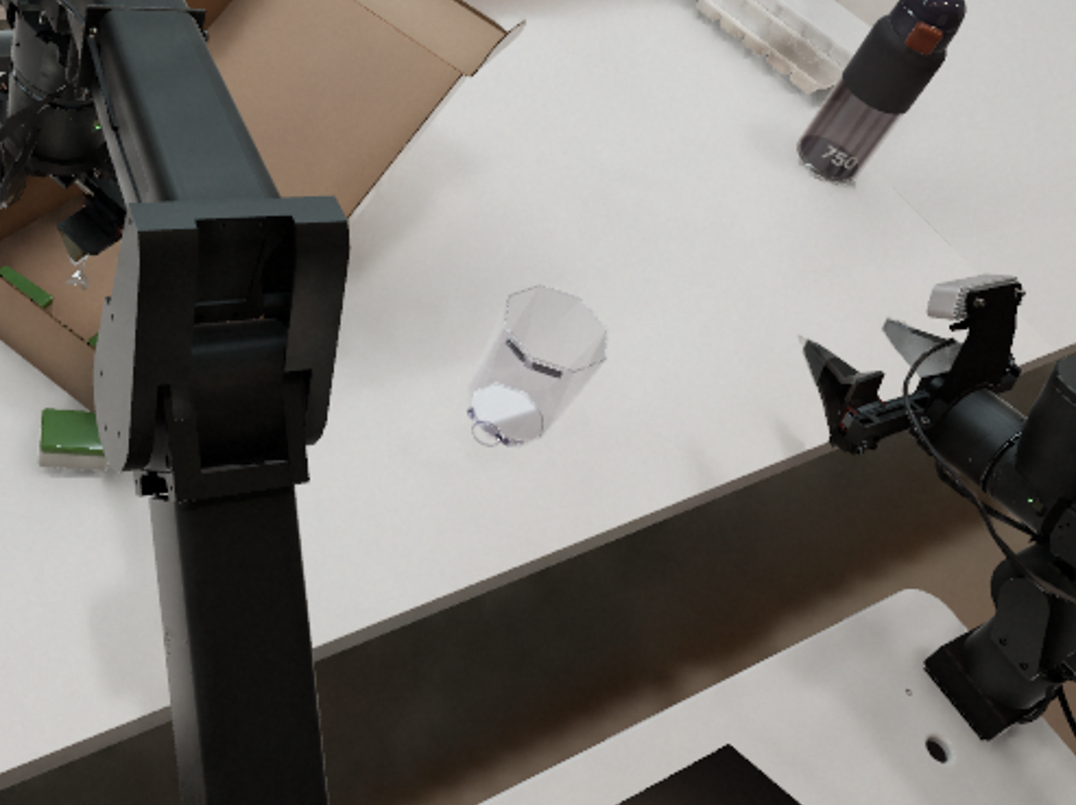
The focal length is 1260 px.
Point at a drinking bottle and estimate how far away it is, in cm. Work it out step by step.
Pixel: (891, 66)
Edges: (851, 59), (914, 100)
Size in pixels = √((914 − 851)² + (100 − 59)²) = 75 px
Actual size ≈ 7.4 cm
Depth = focal length × actual size / size in pixels = 1260 × 7.4 / 75 = 124.3 cm
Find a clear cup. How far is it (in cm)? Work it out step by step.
Pixel: (513, 393)
Edges: (504, 445), (571, 294)
Size in pixels = √((571 − 504)² + (445 − 294)²) = 165 px
Actual size ≈ 12.0 cm
Depth = focal length × actual size / size in pixels = 1260 × 12.0 / 165 = 91.6 cm
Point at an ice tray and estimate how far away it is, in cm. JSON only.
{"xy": [817, 7], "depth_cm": 141.7}
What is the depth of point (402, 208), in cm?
108.4
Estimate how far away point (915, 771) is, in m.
0.86
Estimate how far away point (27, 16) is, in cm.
64.5
